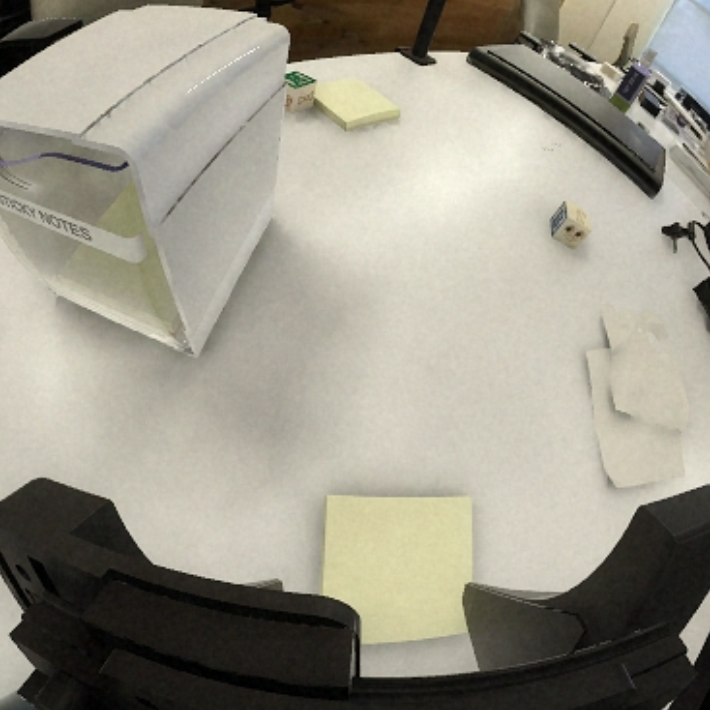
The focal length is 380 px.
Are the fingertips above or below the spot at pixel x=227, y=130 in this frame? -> In the frame, the fingertips are below the spot at pixel x=227, y=130.
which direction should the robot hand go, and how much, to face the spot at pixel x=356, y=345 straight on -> Move the gripper 14mm to the left and 78mm up.
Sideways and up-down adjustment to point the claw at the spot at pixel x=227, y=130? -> Shift 60mm to the left and 180mm up.
